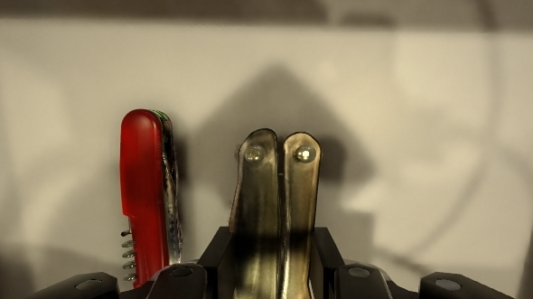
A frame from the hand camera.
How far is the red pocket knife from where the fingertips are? 5.8 cm
